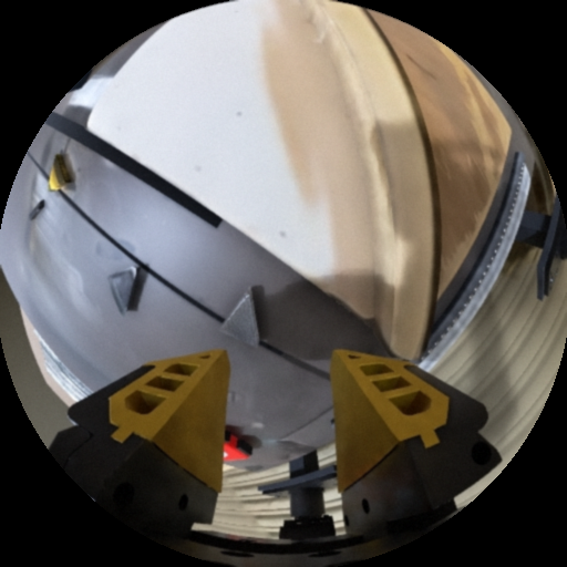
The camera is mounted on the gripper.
The distance from the camera to the silver metal moulding strip at (480, 279) comes out to 10 cm.
From where the picture was taken, the triangular offcut at (240, 326) is about 11 cm away.
In camera coordinates, the point at (318, 124) has a depth of 7 cm.
The camera depth at the point at (387, 223) is 7 cm.
From the viewpoint of this photo, the point at (316, 132) is 7 cm away.
The range from the camera to the point at (406, 412) is 4 cm.
